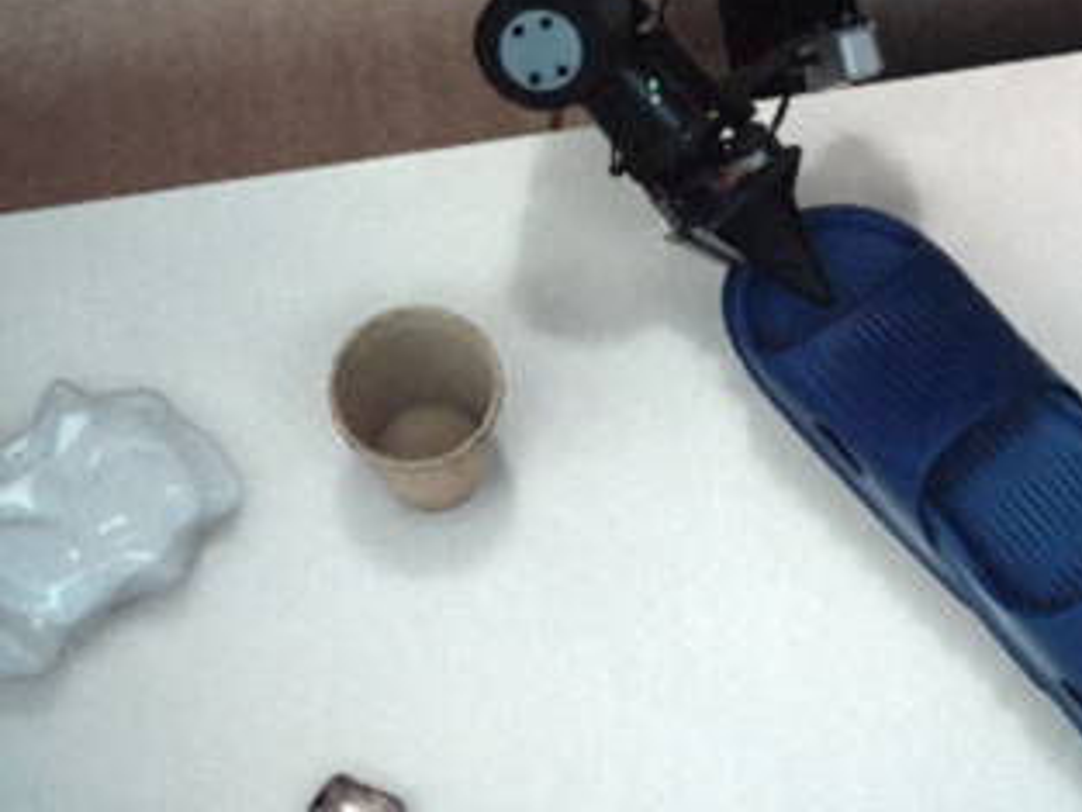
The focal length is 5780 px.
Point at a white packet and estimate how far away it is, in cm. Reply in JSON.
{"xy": [136, 478], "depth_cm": 276.2}
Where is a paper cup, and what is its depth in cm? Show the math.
Pixel: (426, 385)
Endpoints: (362, 456), (493, 347)
Apparent size = sqrt((493 - 362)**2 + (456 - 347)**2) = 170 px
Actual size ~ 8.0 cm
Distance = focal length * actual size / apparent size = 5780 * 8.0 / 170 = 272.0 cm
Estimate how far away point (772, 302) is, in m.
2.725
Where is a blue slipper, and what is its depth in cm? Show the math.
Pixel: (924, 336)
Endpoints: (864, 500), (1030, 344)
Apparent size = sqrt((1030 - 864)**2 + (500 - 344)**2) = 228 px
Actual size ~ 10.8 cm
Distance = focal length * actual size / apparent size = 5780 * 10.8 / 228 = 273.8 cm
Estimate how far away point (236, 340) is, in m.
2.831
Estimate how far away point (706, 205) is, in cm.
272.8
